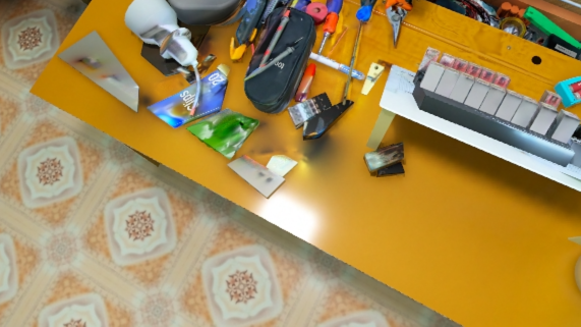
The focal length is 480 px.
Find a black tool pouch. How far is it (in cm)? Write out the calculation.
Pixel: (286, 74)
Opposite edges: (261, 110), (298, 9)
Apparent size = √((298 - 261)² + (110 - 9)²) = 108 px
Physical size ≈ 20.3 cm
Depth = focal length · physical size / apparent size = 480 · 20.3 / 108 = 90.2 cm
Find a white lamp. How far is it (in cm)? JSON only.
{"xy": [163, 22], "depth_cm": 89.1}
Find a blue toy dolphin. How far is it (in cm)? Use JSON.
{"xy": [561, 88], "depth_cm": 83.9}
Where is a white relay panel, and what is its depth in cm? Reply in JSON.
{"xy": [478, 114], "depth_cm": 66.5}
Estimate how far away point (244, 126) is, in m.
0.88
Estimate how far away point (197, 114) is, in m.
0.90
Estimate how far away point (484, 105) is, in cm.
68.3
